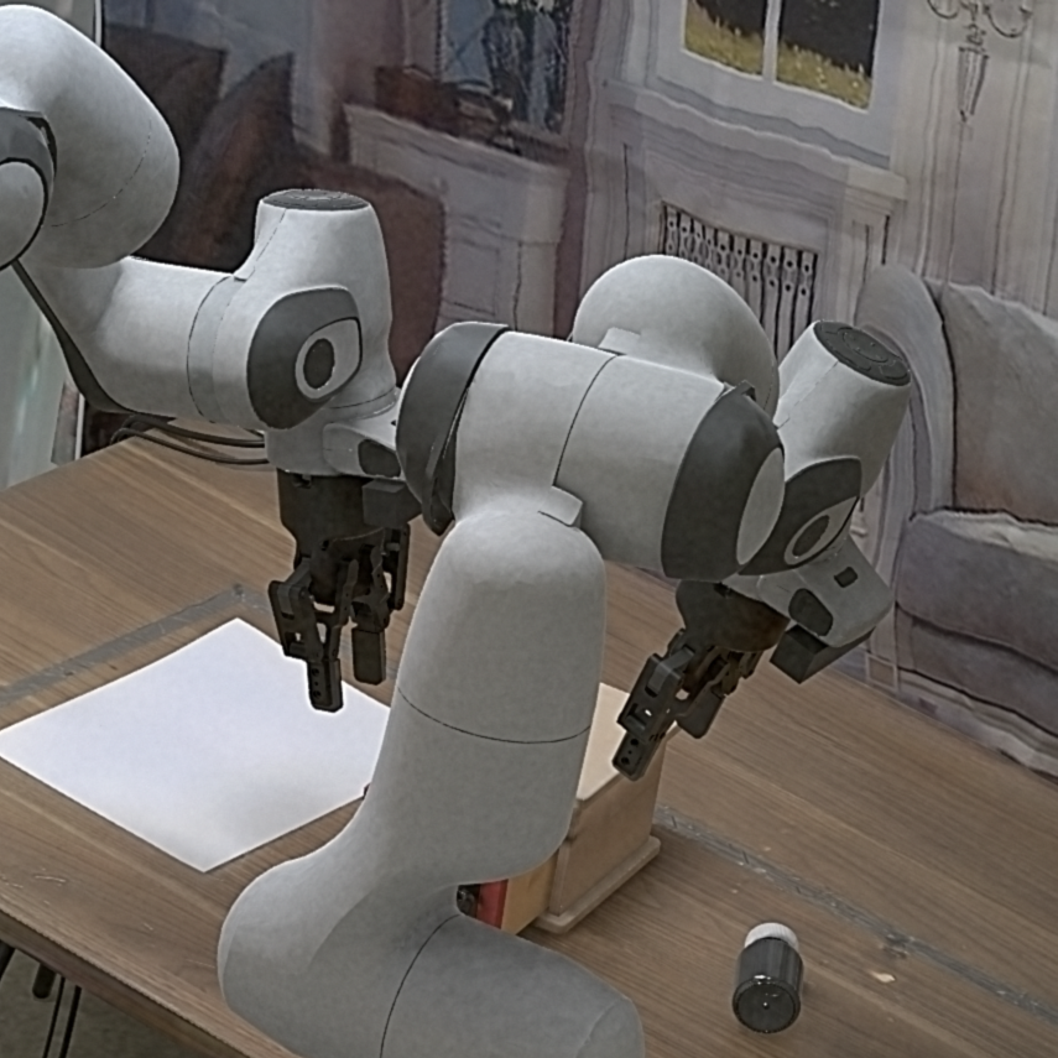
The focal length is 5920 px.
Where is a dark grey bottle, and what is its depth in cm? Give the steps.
Position in the image: (780, 990)
Edges: (763, 1034), (772, 936)
Span in the image = √((772 − 763)² + (1034 − 936)²) = 98 px
Physical span ≈ 6.9 cm
Distance from the camera = focal length × physical span / span in the image = 5920 × 6.9 / 98 = 416.8 cm
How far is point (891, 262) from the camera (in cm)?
426.3
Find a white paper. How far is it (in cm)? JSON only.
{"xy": [225, 766], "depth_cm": 419.4}
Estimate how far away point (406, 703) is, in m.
3.225
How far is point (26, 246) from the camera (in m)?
3.414
